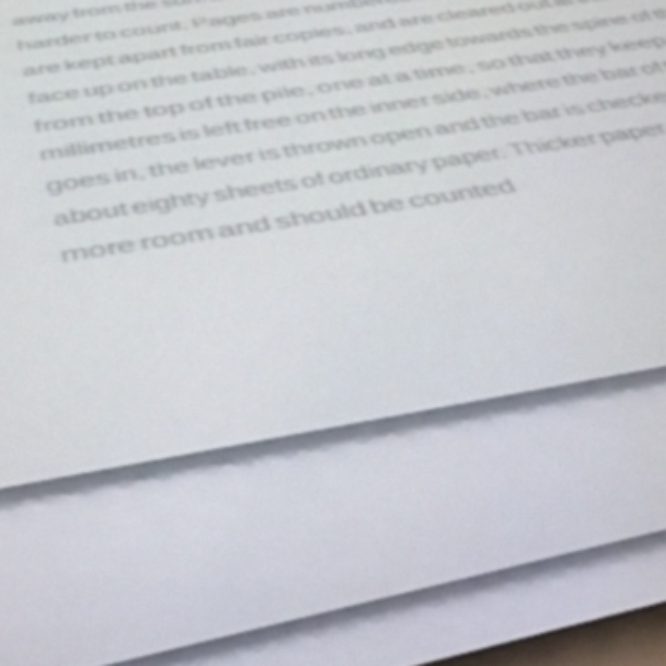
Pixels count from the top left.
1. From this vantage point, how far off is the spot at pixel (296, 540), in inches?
4.6 in.
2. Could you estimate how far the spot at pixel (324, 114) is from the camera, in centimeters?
16.2 cm.
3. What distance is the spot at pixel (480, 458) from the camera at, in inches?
5.0 in.
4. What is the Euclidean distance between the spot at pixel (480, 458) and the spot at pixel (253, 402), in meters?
0.024 m.
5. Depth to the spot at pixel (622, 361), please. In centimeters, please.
13.3 cm.
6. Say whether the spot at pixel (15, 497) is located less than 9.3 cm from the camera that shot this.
No.
